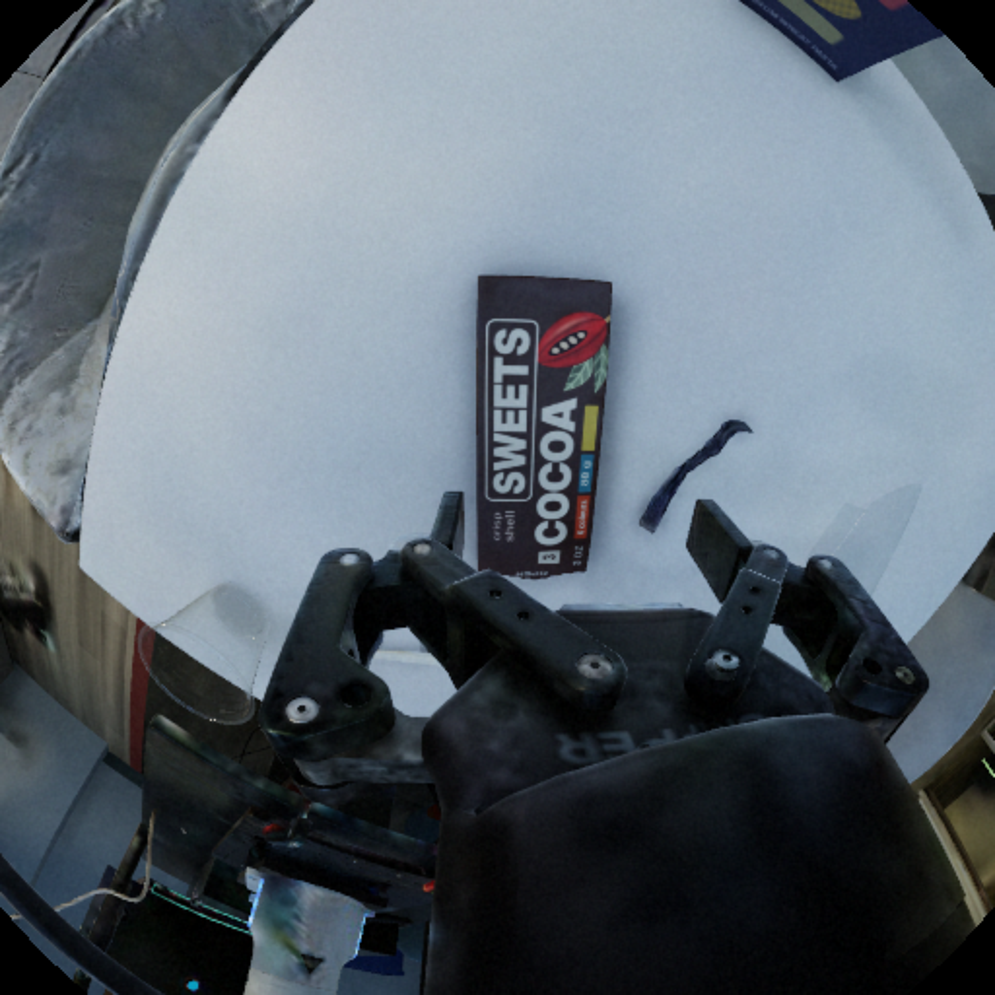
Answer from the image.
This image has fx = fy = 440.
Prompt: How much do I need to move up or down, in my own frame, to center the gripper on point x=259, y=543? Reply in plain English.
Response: Approximately 0.069 m down.

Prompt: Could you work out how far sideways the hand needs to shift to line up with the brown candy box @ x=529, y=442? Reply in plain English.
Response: 0.016 m to the left.

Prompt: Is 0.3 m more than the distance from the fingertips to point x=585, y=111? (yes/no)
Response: Yes

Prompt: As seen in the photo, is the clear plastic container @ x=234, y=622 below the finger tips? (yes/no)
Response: Yes.

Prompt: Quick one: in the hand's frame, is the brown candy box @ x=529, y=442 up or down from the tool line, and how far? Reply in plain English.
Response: Shift 0.005 m up to line up.

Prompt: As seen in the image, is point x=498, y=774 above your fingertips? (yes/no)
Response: No.

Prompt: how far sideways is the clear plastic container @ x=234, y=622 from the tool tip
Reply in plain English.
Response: Close to 0.207 m to the left.

